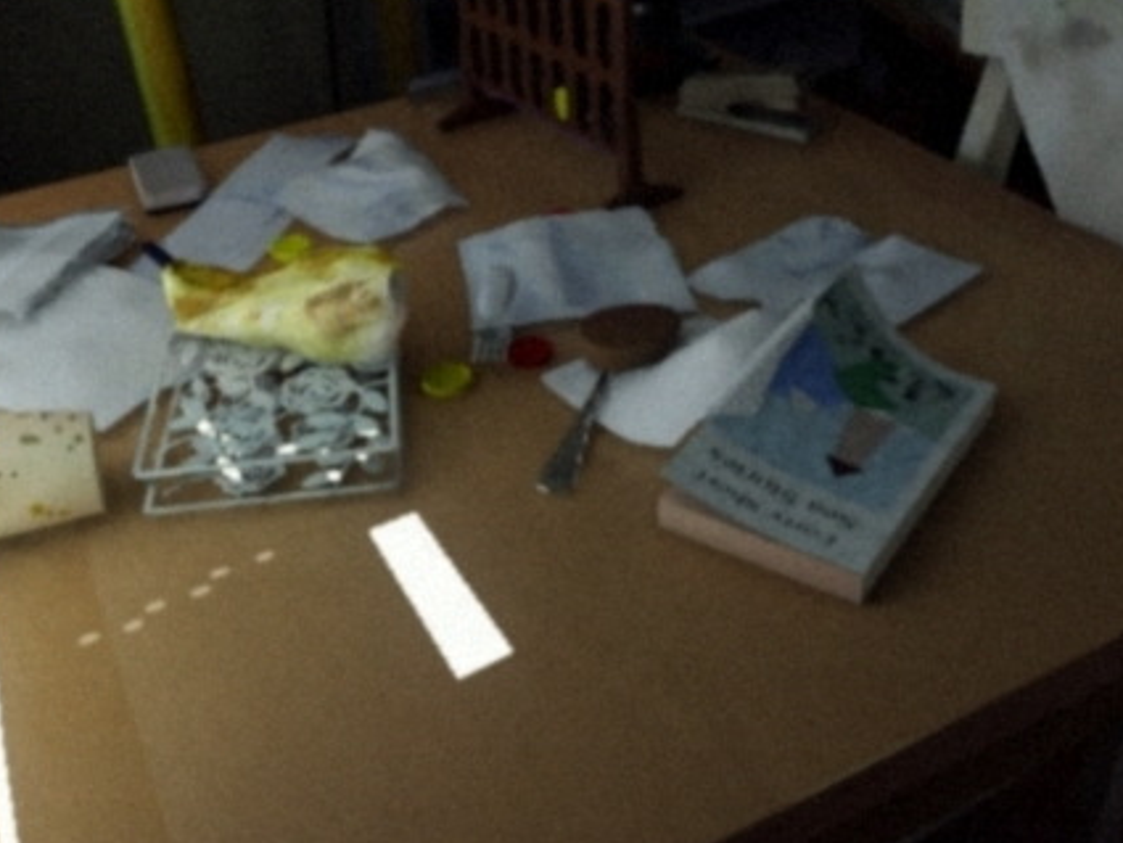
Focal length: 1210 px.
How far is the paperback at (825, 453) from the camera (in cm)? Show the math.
Physical size ≈ 11.4 cm
Edge pixels: (763, 399), (912, 528)
Apparent size = √((912 - 763)² + (528 - 399)²) = 197 px
Depth = focal length · physical size / apparent size = 1210 · 11.4 / 197 = 70.0 cm
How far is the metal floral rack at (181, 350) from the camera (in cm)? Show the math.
Physical size ≈ 15.9 cm
Edge pixels: (145, 422), (401, 422)
Apparent size = 401 - 145 = 256 px
Depth = focal length · physical size / apparent size = 1210 · 15.9 / 256 = 75.2 cm
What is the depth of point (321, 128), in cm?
120.5
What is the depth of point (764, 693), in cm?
59.2
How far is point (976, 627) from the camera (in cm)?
61.8
